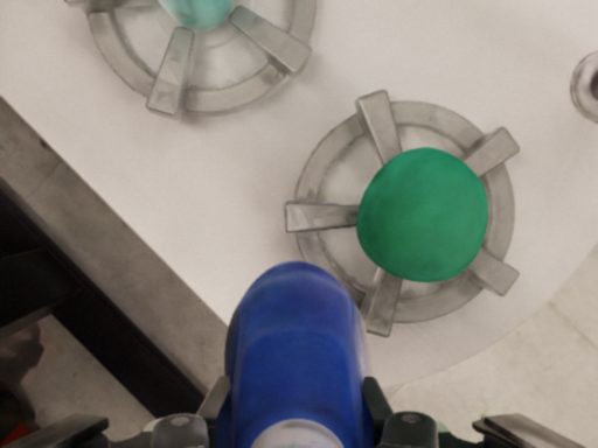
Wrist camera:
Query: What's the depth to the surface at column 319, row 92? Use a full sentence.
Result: The surface at column 319, row 92 appears at a camera distance of 11.7in.
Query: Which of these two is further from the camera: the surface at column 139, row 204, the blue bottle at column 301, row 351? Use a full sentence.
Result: Comparing the surface at column 139, row 204 with the blue bottle at column 301, row 351, the object at greater depth is the surface at column 139, row 204.
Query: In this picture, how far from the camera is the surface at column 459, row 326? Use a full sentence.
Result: The camera is separated from the surface at column 459, row 326 by 12.1in.
